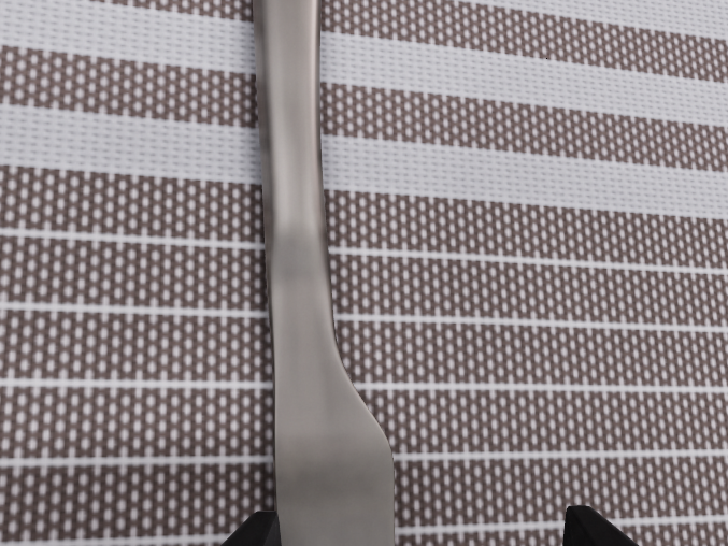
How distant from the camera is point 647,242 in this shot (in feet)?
0.597

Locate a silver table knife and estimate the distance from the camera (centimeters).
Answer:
(338, 541), 14.4 centimeters

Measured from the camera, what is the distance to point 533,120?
0.184 m

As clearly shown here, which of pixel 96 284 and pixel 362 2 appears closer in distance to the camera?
pixel 96 284

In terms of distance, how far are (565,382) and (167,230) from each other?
7.9cm

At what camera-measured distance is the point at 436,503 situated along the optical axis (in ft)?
0.502

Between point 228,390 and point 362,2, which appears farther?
point 362,2

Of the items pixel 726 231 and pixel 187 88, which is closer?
pixel 187 88

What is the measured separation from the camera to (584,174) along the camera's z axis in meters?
0.183

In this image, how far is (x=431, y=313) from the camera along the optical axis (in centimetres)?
16.5

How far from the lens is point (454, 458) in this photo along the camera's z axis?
15.7 centimetres

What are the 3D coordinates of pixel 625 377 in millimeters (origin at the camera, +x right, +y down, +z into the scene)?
(51, 21, 170)

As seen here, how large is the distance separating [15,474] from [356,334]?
2.39 inches

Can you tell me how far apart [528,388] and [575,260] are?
0.029m

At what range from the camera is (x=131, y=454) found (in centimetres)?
14.4

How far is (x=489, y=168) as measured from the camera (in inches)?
7.01

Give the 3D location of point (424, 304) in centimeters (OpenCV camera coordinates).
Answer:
(1.1, 0.6, 16.5)

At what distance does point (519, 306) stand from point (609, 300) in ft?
0.065
